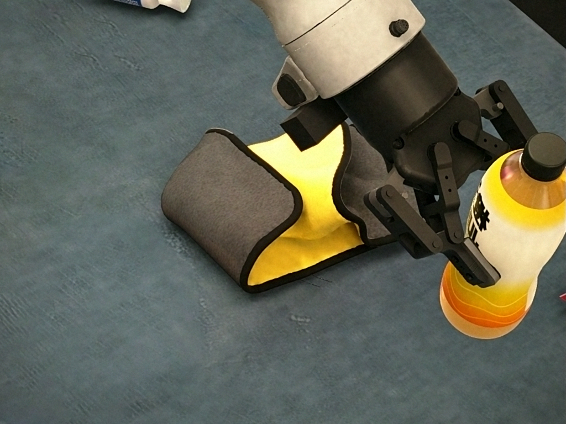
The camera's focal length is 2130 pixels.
**Is distance camera to the spot at [339, 93] smaller than 1 m? Reply YES or NO.**
NO

**I need to know which is nearer the camera, the spot at [446, 243] or the spot at [371, 167]. Answer in a sentence.**
Looking at the spot at [446, 243] and the spot at [371, 167], the camera sits closer to the spot at [446, 243].

**I want to know how far the spot at [500, 99] is from the camera. Measure in metres. Answer in a sentence.**
The spot at [500, 99] sits 1.47 m from the camera.

**How far into the scene is the spot at [490, 189], counting from the camera, in metres? Answer in a sentence.**
The camera sees the spot at [490, 189] at a depth of 1.41 m.

**does the spot at [410, 228] sit further than 2.3 m away from the lens
Reply YES or NO.**
NO

**Report the depth value at the spot at [391, 22]. Measure in metres. Answer in a sentence.**
The z-distance from the camera to the spot at [391, 22] is 1.41 m.

